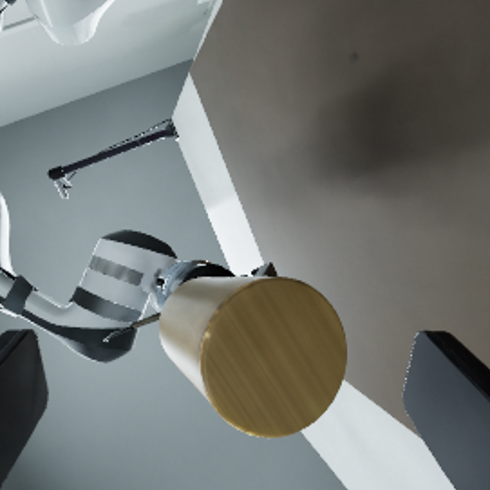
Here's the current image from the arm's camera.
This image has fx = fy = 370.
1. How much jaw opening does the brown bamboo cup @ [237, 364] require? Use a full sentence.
To grasp the brown bamboo cup @ [237, 364], the gripper must open about 0.08 metres.
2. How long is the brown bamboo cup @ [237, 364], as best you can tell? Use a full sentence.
Along its longest axis, the brown bamboo cup @ [237, 364] measures 0.11 metres.
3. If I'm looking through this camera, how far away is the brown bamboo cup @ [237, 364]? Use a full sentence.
From the lens, the brown bamboo cup @ [237, 364] is about 0.18 metres away.
